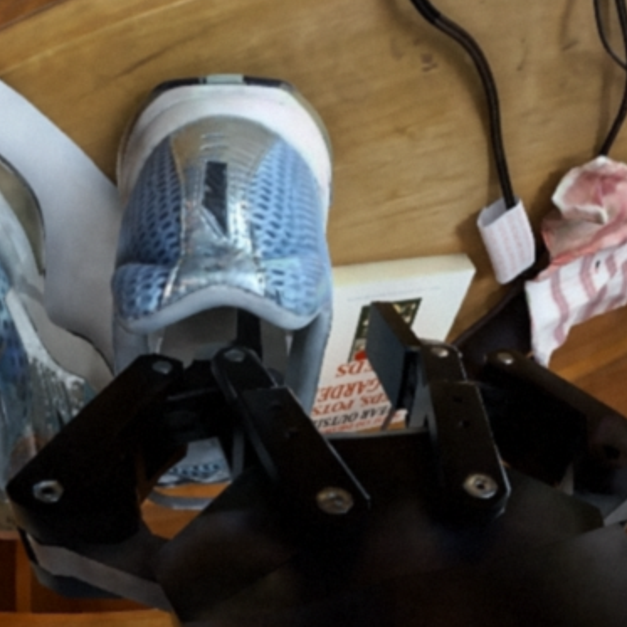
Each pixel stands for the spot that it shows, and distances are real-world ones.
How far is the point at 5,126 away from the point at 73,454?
0.487 feet

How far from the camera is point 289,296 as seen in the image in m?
0.124

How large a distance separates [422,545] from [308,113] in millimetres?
145

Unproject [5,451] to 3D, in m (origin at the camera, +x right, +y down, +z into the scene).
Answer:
(-0.111, 0.055, 0.154)

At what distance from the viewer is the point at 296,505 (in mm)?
75

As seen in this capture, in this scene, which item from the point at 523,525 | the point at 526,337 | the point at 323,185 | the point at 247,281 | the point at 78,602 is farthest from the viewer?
the point at 78,602

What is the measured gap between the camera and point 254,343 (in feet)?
0.449

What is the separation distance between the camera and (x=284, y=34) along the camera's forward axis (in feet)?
0.546

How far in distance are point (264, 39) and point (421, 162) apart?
10.3 centimetres

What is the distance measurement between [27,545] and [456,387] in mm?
96

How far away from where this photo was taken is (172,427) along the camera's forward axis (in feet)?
0.392

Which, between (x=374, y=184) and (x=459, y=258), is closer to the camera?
(x=374, y=184)

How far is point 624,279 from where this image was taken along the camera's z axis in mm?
357

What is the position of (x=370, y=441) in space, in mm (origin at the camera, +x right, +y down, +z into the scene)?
(12, 27, 102)

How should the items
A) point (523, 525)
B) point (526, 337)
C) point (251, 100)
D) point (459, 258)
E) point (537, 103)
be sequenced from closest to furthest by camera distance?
point (523, 525), point (251, 100), point (537, 103), point (459, 258), point (526, 337)

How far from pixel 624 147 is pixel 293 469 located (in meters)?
0.304

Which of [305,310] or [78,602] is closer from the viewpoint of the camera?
[305,310]

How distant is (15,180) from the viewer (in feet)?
0.556

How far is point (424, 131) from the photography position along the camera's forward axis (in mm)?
220

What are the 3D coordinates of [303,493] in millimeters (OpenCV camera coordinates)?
(-1, 29, 77)

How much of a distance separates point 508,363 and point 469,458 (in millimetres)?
50

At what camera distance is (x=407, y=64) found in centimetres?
19.0

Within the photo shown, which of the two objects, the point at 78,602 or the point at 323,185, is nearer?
the point at 323,185
